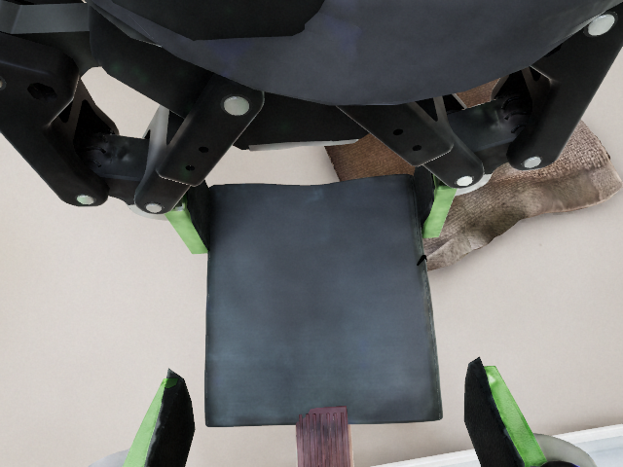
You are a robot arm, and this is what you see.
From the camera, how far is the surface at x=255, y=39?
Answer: Roughly 7cm.
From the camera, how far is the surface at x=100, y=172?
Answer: Roughly 14cm.
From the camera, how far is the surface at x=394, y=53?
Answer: Roughly 7cm.
